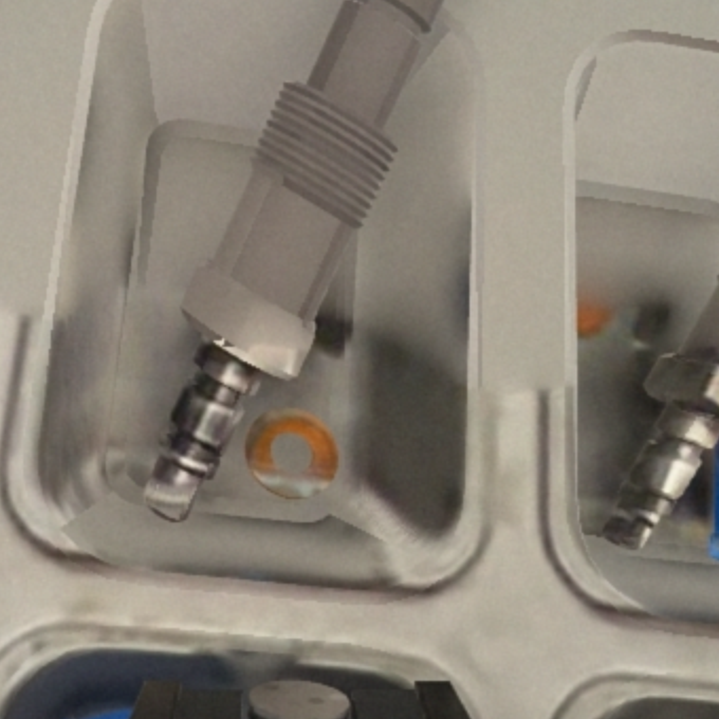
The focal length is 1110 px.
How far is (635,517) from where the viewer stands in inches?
7.82

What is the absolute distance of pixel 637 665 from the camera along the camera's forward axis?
168mm

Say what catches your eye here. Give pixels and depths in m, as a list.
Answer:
- metal injector (341, 132): 0.166 m

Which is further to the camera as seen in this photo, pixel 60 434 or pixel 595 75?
pixel 595 75

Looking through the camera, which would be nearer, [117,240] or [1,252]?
[1,252]

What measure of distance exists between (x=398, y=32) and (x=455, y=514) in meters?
0.073

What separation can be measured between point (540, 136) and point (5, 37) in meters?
0.087

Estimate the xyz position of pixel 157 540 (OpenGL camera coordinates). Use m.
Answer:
(-0.030, -0.027, -0.169)

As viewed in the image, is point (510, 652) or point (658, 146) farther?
point (658, 146)

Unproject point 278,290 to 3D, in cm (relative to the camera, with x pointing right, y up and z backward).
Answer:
(-1.3, 1.1, -17.0)

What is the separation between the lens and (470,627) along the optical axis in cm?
16.3

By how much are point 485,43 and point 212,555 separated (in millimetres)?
94

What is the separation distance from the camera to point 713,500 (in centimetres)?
21.6

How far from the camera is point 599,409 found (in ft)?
0.704

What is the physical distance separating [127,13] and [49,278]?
0.049 meters

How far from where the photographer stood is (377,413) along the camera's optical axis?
0.193m

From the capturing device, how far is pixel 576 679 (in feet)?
0.541

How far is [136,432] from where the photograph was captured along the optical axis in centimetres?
19.1
